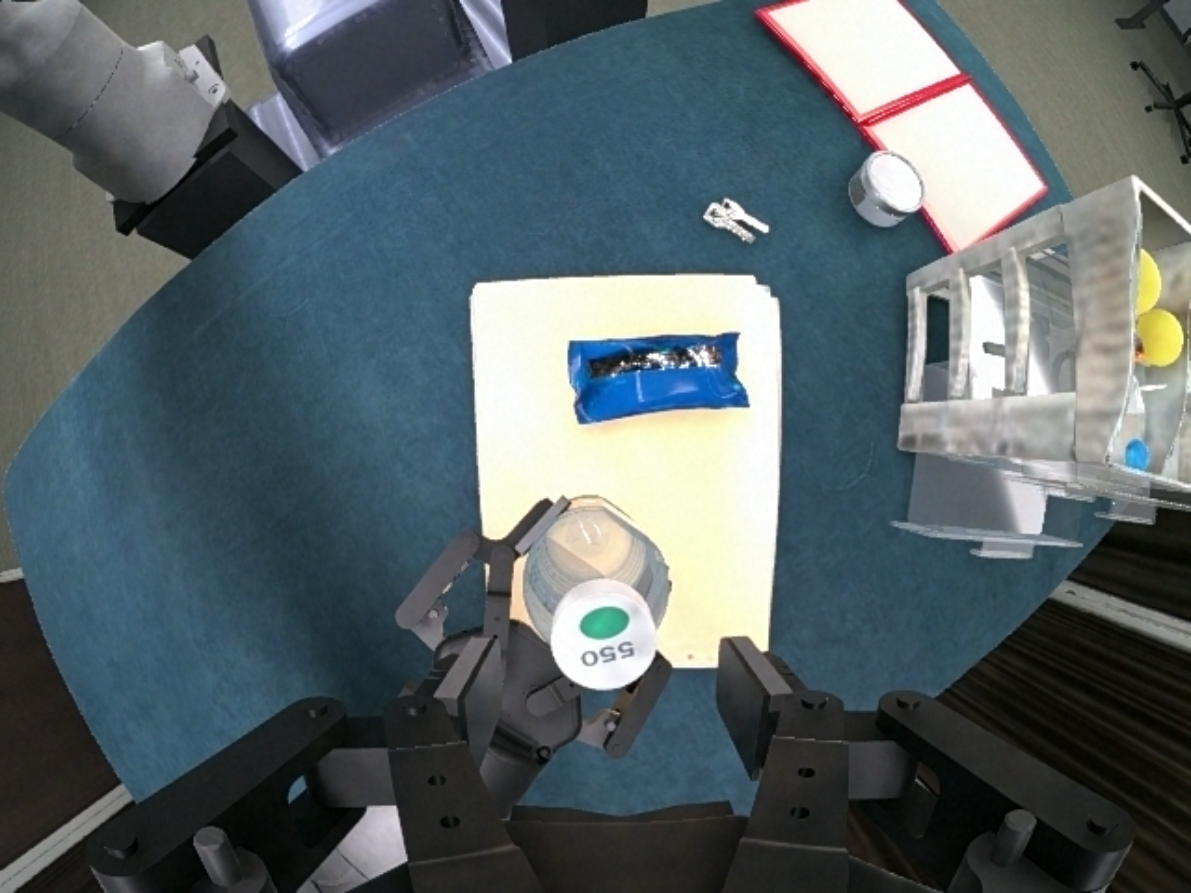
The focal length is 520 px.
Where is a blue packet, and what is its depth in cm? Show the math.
Location: (611, 389)
Opposite edges: (569, 383), (738, 365)
Size in the image = sqrt((738 - 569)^2 + (383 - 365)^2) = 170 px
Real size ≈ 12.3 cm
Depth = focal length * real size / size in the image = 520 * 12.3 / 170 = 37.6 cm
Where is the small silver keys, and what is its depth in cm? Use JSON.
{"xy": [734, 213], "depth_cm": 37.2}
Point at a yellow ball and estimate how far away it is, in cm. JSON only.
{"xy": [1165, 341], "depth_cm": 16.0}
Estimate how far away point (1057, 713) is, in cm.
45.9
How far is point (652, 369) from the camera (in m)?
0.345
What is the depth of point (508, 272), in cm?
37.4
